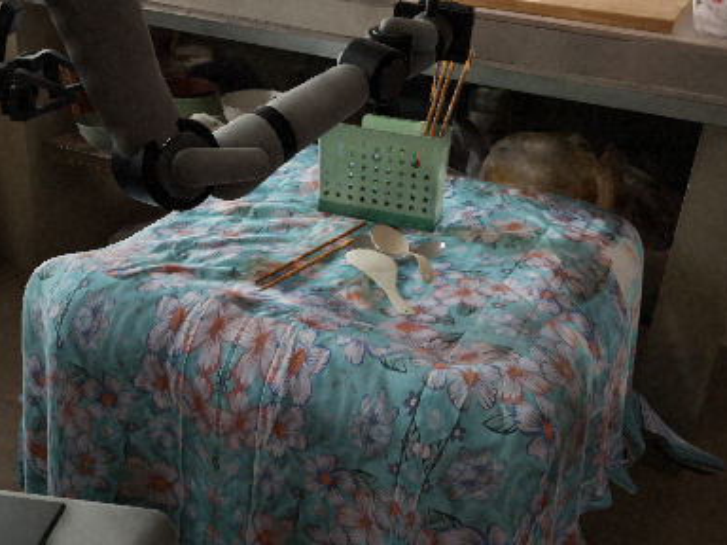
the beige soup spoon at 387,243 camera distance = 124.4 cm
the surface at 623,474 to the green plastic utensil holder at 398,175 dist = 55.1 cm
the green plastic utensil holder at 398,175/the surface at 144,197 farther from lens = the green plastic utensil holder at 398,175
